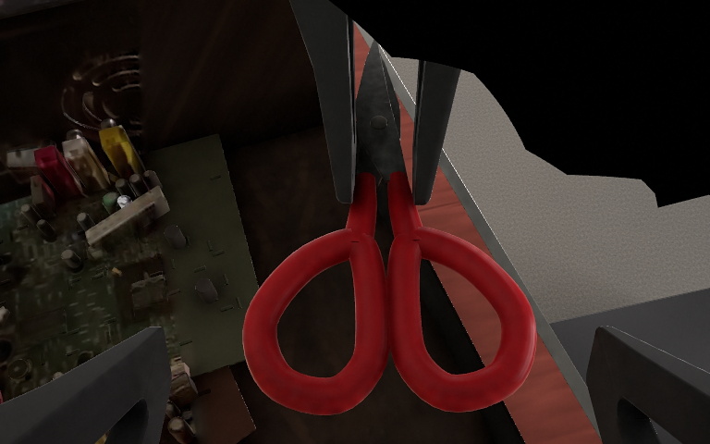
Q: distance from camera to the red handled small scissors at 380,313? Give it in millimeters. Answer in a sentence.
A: From the lens, the red handled small scissors at 380,313 is about 139mm away.
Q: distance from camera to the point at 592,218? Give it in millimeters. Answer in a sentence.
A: From the lens, the point at 592,218 is about 1320mm away.
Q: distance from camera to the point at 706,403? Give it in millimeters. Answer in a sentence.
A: From the lens, the point at 706,403 is about 87mm away.
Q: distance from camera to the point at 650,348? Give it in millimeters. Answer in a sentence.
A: From the lens, the point at 650,348 is about 109mm away.
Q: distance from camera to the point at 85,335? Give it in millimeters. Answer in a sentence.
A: From the lens, the point at 85,335 is about 301mm away.
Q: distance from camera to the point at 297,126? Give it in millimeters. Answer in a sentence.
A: From the lens, the point at 297,126 is about 390mm away.
